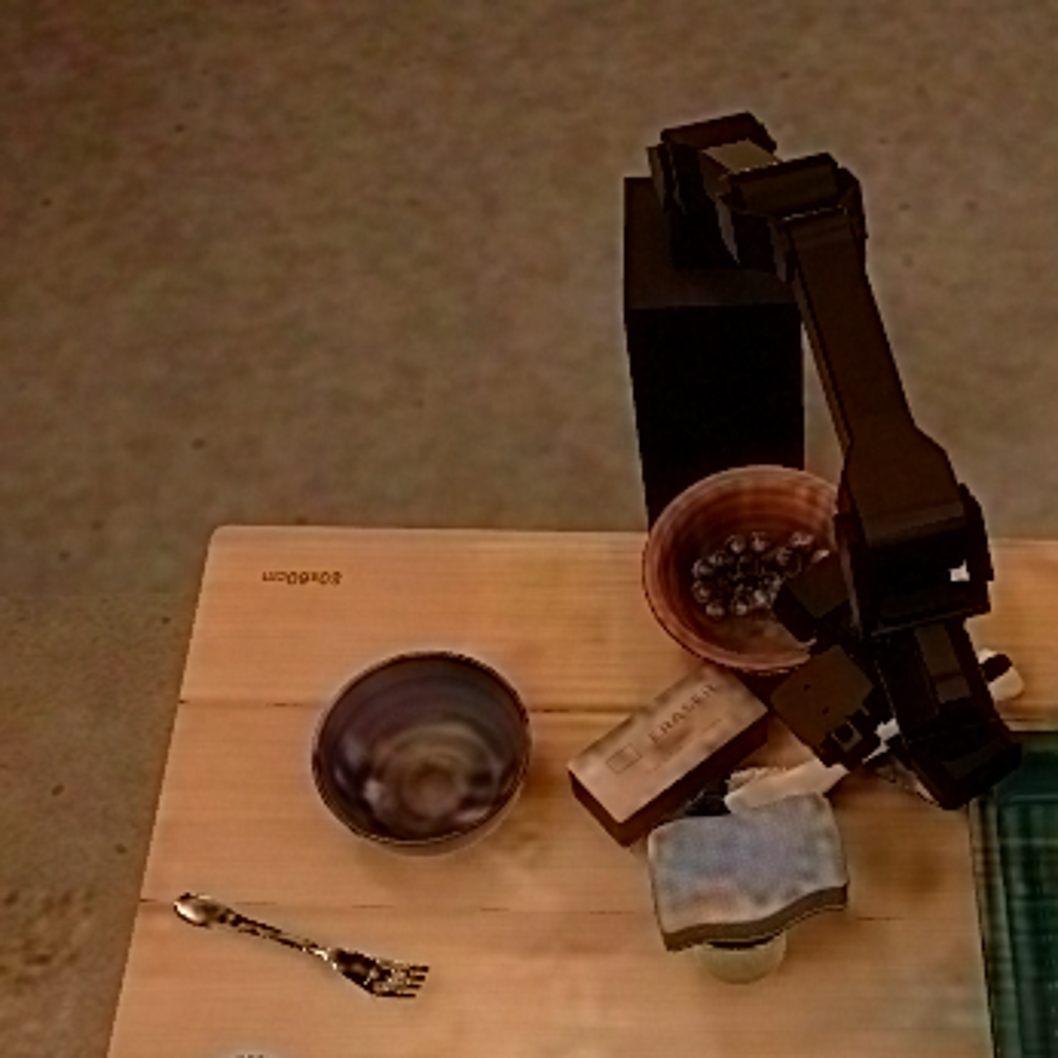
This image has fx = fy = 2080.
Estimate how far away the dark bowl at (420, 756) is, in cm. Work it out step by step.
True span ≈ 14.0 cm
Edges: (312, 753), (528, 753)
Apparent span = 528 - 312 = 216 px
Distance = focal length * true span / apparent span = 2080 * 14.0 / 216 = 134.8 cm
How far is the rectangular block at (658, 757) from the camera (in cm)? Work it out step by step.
True span ≈ 13.2 cm
Edges: (590, 810), (749, 690)
Apparent span = sqrt((749 - 590)^2 + (810 - 690)^2) = 199 px
Distance = focal length * true span / apparent span = 2080 * 13.2 / 199 = 138.0 cm
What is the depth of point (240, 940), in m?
1.350
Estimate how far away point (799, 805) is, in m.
1.251
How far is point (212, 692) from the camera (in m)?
1.450
